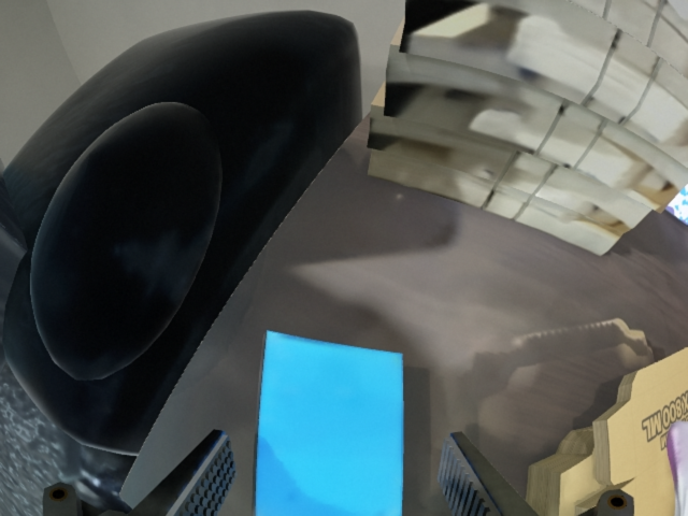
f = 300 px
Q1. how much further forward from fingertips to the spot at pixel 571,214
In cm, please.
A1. 10.7 cm

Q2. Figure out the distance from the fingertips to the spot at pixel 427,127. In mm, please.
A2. 209 mm

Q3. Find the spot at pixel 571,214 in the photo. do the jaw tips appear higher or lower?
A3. lower

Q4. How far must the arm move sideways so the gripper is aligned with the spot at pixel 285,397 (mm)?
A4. left 23 mm

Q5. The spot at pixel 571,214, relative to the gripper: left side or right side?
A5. right

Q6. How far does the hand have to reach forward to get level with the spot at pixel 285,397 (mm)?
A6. 15 mm

